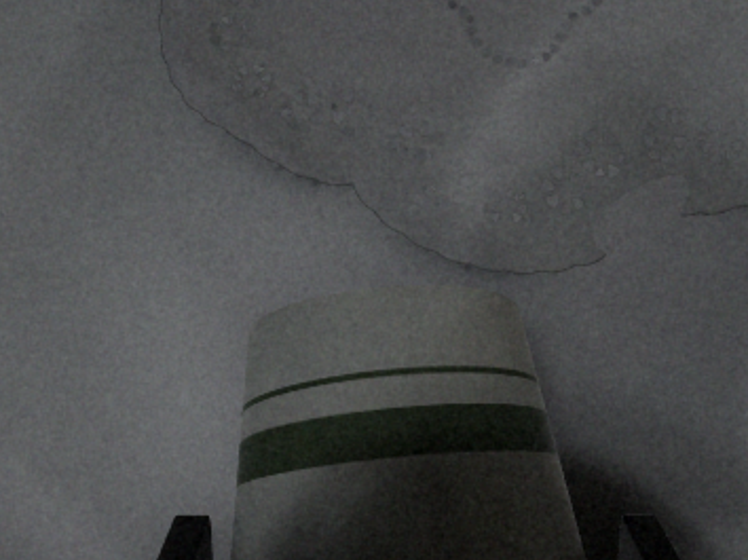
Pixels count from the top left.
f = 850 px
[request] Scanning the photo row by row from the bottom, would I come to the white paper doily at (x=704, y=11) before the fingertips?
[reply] no
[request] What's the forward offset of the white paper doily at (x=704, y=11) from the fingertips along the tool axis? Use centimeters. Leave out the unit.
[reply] 8.4
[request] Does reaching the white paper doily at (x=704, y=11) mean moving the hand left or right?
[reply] right
